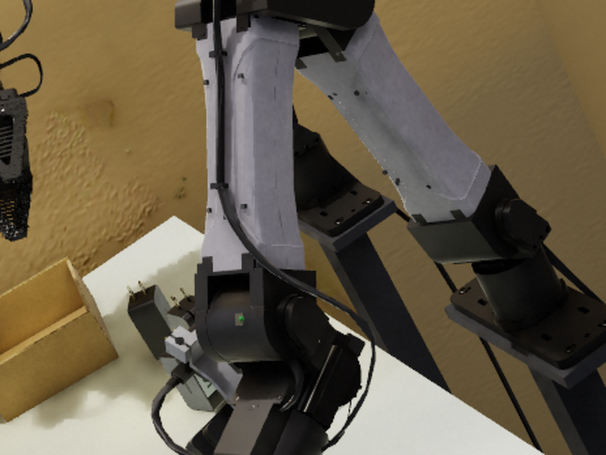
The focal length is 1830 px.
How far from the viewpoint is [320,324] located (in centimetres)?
129.2

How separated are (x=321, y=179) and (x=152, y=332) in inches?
10.35

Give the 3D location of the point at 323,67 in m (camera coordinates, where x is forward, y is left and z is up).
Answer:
(1.390, -0.015, 0.121)

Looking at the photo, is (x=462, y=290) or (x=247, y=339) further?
(x=462, y=290)

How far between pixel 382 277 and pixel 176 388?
335mm

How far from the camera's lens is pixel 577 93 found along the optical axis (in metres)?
2.307

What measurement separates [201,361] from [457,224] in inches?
9.33

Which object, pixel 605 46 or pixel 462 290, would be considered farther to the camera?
pixel 605 46

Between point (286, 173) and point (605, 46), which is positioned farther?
point (605, 46)

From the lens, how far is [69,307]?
203.6 cm

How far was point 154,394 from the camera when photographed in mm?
1788

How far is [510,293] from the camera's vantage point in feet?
5.041

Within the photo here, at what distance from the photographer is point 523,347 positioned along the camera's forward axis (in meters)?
1.542

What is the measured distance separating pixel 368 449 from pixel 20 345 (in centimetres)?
62.5

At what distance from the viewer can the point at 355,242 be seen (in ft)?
6.543

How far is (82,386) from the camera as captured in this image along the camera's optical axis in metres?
1.876

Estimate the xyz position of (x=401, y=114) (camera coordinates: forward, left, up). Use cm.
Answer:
(142.1, -7.6, 8.8)
